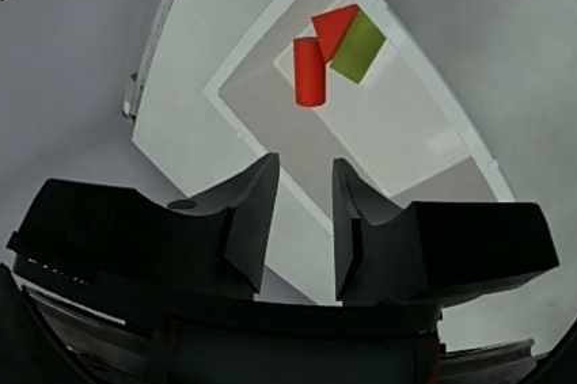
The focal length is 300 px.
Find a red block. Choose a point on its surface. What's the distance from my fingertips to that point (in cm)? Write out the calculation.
Where the fingertips would meet: pixel (307, 154), depth ≈ 14.4 cm
Red block: pixel (312, 84), depth ≈ 21.8 cm
Ahead = object depth - fingertip depth = 21.8 - 14.4 = 7.4 cm
Right of the fingertips ≈ 0.3 cm
Down from the fingertips ≈ -5.2 cm
Distance = √(ahead² + right² + down²) = √(7.4² + 0.3² + (-5.2)²) = 9.0 cm
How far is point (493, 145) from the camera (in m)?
0.211
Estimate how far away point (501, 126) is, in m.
0.201
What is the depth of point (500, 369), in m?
0.027
